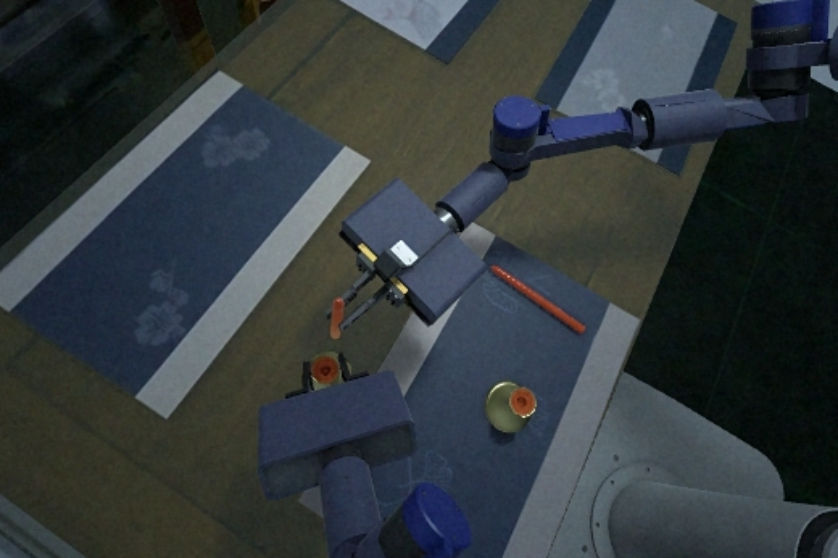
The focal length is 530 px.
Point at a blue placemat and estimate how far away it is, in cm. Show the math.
Location: (108, 287)
Opposite edges: (72, 356), (273, 101)
Size in pixels = √((273 − 72)² + (356 − 101)²) = 325 px
Real size ≈ 45.5 cm
Distance from the camera = focal length × real size ÷ size in pixels = 530 × 45.5 ÷ 325 = 74.2 cm
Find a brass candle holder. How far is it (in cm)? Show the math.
Location: (500, 402)
Opposite edges: (486, 396), (530, 418)
Size in pixels = √((530 − 486)² + (418 − 396)²) = 49 px
Real size ≈ 6.5 cm
Distance from the camera = focal length × real size ÷ size in pixels = 530 × 6.5 ÷ 49 = 70.3 cm
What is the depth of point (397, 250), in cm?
57.0
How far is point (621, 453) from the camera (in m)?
1.137
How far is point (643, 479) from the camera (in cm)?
111.2
